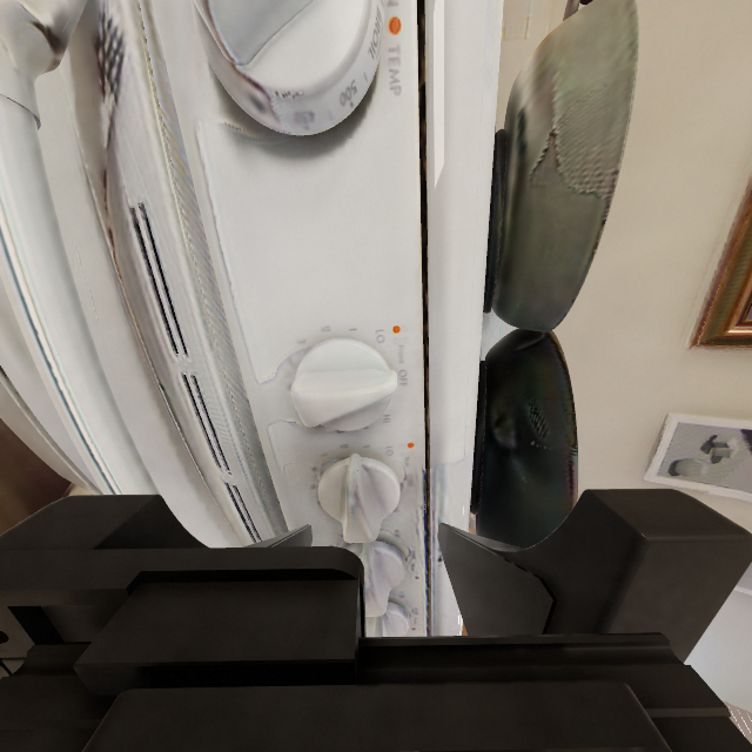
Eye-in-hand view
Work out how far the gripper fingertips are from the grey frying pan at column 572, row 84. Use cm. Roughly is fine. 25 centimeters
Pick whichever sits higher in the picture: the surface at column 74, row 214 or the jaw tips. The surface at column 74, row 214
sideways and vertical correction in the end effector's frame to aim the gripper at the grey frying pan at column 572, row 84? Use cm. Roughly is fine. Right 10 centimeters and up 23 centimeters
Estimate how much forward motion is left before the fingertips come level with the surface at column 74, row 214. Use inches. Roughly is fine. 3 inches
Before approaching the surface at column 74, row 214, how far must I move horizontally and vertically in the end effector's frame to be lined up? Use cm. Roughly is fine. Left 19 centimeters and up 18 centimeters
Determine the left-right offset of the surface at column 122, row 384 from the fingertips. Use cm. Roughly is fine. Left 21 centimeters
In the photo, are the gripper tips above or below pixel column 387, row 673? Above
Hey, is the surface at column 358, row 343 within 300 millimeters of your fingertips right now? Yes
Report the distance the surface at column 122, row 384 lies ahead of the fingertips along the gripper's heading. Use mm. 79 millimeters
